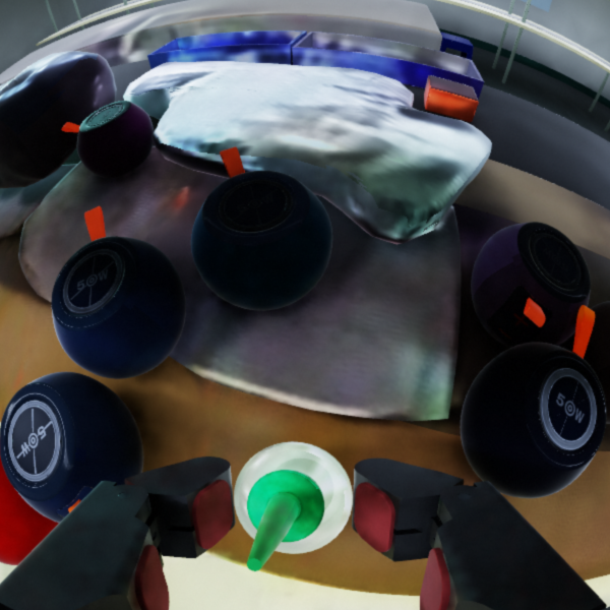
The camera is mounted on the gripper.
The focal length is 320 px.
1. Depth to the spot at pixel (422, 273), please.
333 mm.
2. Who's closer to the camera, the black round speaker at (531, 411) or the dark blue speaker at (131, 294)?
The black round speaker.
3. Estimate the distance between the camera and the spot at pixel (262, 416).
269 mm.
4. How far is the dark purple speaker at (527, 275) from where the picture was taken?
226 mm.
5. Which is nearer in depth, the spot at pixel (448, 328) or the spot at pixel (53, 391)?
The spot at pixel (53, 391).
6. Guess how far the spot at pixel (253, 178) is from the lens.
271 mm.
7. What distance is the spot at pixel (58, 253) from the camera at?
358 mm.
